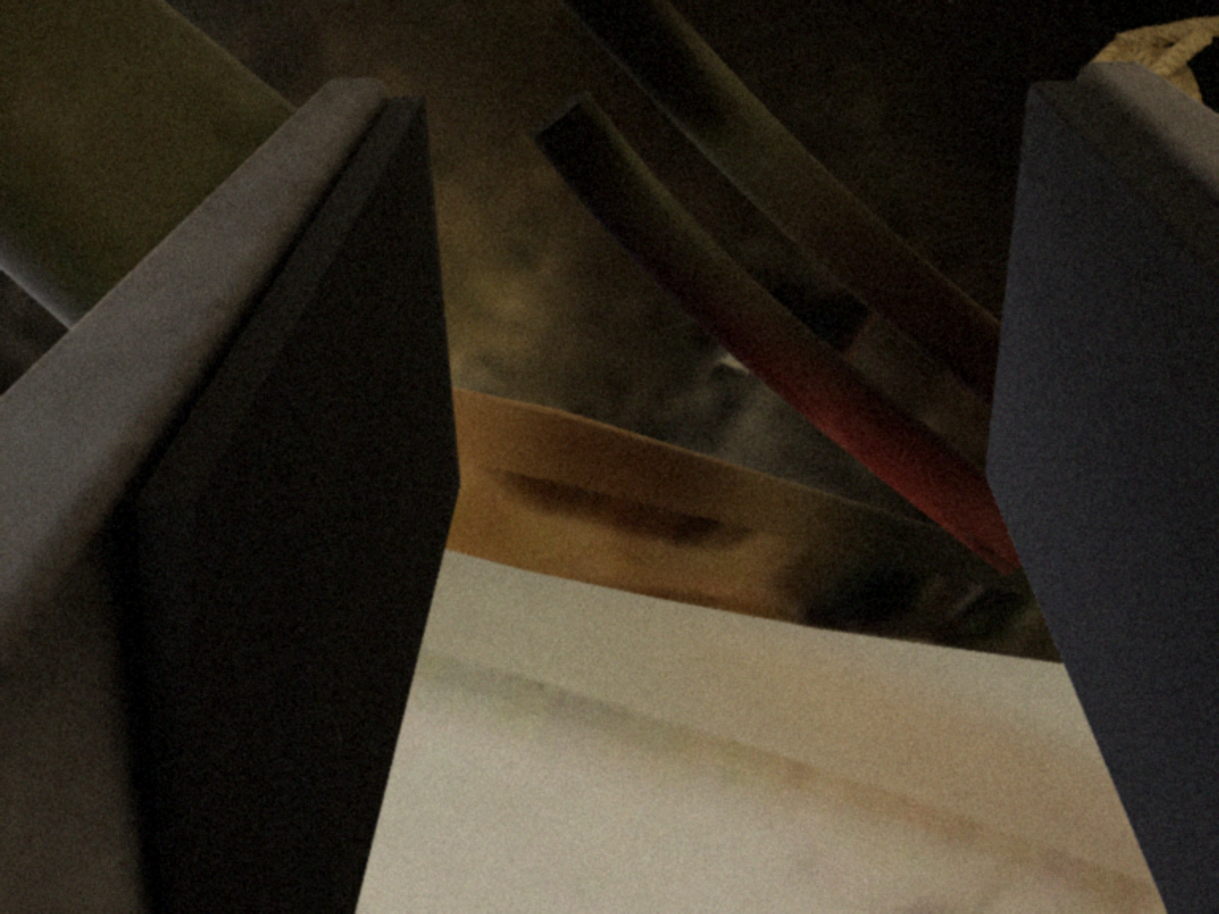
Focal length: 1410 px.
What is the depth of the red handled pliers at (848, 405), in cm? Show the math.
Actual size ≈ 11.2 cm
Endpoints: (546, 115), (1017, 567)
Size in the image = √((1017 - 546)² + (567 - 115)²) = 653 px
Distance from the camera = focal length × actual size / size in the image = 1410 × 11.2 / 653 = 24.2 cm
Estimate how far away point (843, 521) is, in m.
0.250
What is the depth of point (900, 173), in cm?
25.0
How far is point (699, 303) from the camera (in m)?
0.243
